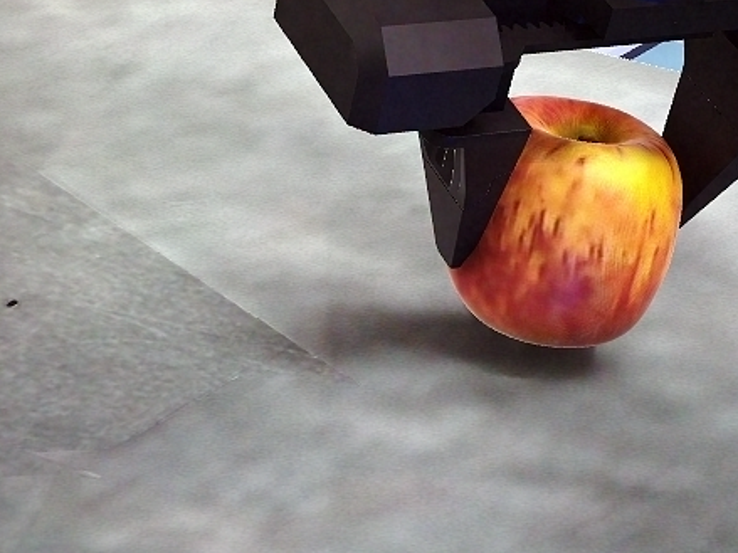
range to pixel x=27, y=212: 771 millimeters.
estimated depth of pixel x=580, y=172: 641 millimeters.
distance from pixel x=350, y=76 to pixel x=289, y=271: 170 millimeters.
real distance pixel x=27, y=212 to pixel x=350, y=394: 166 millimeters.
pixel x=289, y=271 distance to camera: 740 millimeters.
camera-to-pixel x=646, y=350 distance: 702 millimeters.
